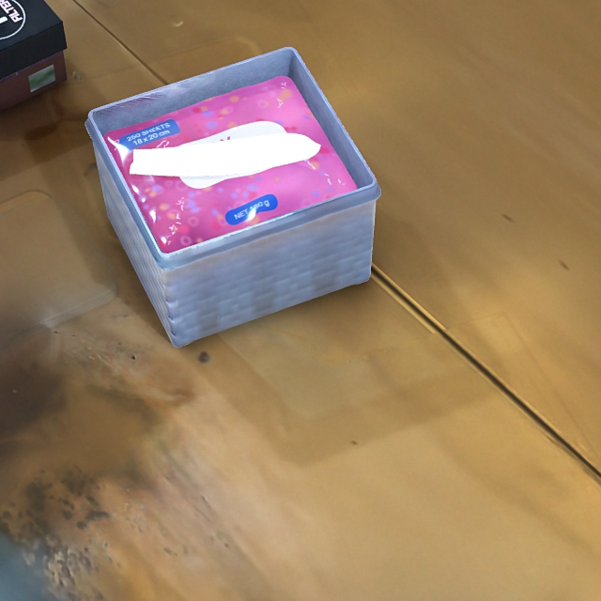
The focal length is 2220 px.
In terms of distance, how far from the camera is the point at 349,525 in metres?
1.20

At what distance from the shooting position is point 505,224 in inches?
52.34

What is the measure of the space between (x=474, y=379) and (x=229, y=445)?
14.4cm

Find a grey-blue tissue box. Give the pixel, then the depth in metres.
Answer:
(243, 292), 1.261 metres

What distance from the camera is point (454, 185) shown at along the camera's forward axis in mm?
1350

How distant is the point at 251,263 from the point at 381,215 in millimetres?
125

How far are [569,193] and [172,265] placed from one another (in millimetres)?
271

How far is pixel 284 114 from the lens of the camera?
129.2 centimetres

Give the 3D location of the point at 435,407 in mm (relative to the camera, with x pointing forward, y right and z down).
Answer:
(1245, 75, 60)

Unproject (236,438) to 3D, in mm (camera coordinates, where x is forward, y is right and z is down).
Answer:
(1235, -36, 76)

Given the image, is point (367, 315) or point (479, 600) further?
point (367, 315)

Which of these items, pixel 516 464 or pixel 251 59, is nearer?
pixel 516 464

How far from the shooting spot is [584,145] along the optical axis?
4.491 feet

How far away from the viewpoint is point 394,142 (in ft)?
4.51

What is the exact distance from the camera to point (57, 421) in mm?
1246

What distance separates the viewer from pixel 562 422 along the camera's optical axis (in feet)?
4.06

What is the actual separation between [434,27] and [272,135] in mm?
214

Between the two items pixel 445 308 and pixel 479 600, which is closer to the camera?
pixel 479 600
